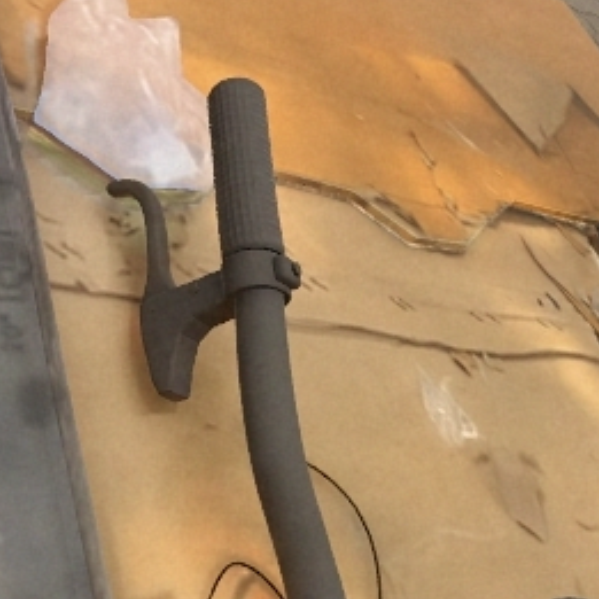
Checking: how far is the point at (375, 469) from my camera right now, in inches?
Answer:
18.2 inches or so.
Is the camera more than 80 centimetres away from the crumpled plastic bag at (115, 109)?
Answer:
no
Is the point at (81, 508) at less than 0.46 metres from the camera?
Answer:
yes
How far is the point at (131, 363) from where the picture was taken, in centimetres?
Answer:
Its depth is about 41.5 centimetres.
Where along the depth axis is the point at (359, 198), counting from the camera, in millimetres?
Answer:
About 620 millimetres from the camera.
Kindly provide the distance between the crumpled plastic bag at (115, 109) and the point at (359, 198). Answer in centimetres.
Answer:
Looks like 21.6 centimetres.
